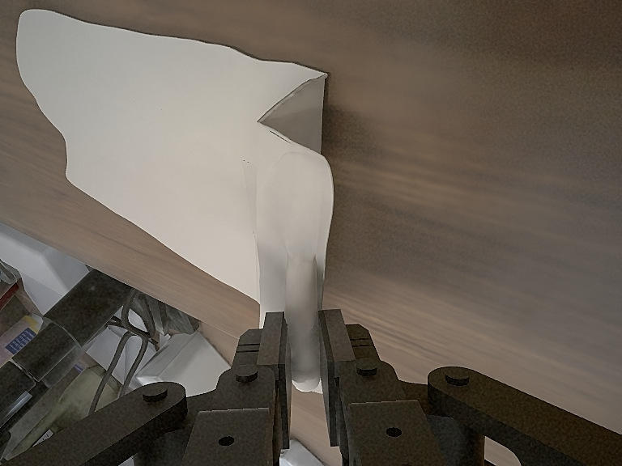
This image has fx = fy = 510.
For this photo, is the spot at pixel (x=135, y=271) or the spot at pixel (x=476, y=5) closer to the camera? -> The spot at pixel (x=476, y=5).
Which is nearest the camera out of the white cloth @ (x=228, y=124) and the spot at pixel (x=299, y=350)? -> The spot at pixel (x=299, y=350).
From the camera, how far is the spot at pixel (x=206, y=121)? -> 208 millimetres.
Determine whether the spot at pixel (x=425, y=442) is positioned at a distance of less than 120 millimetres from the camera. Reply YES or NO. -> YES.
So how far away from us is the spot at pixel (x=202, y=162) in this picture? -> 229 millimetres.
